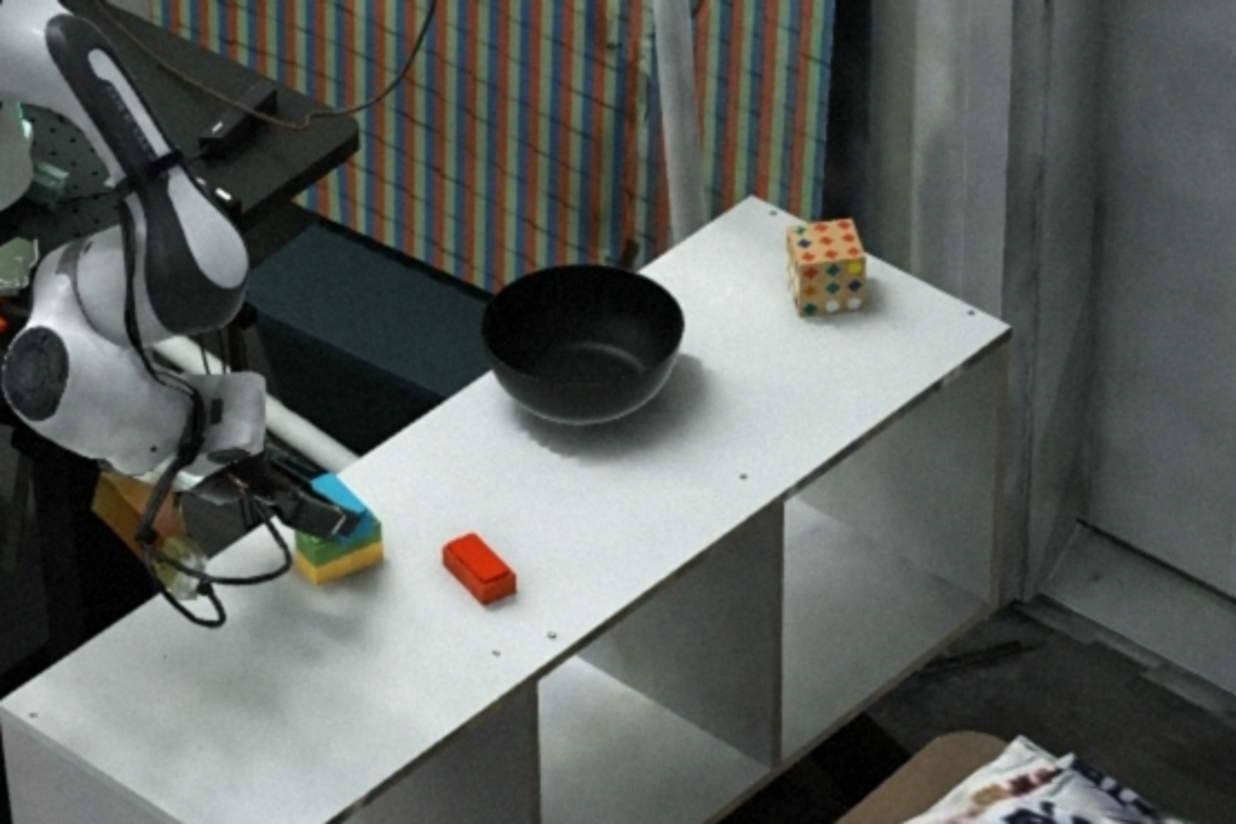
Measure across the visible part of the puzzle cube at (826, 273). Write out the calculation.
Real size ≈ 8.0 cm
Endpoints: (820, 221), (831, 314)
Apparent size = √((831 − 820)² + (314 − 221)²) = 94 px
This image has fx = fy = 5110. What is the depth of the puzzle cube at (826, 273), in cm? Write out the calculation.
Depth = focal length × real size / apparent size = 5110 × 8.0 / 94 = 434.9 cm
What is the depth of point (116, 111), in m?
3.868
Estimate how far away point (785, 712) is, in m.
4.473
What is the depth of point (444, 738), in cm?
401.3
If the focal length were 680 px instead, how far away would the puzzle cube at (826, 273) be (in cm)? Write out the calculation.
Depth = focal length × real size / apparent size = 680 × 8.0 / 94 = 57.9 cm
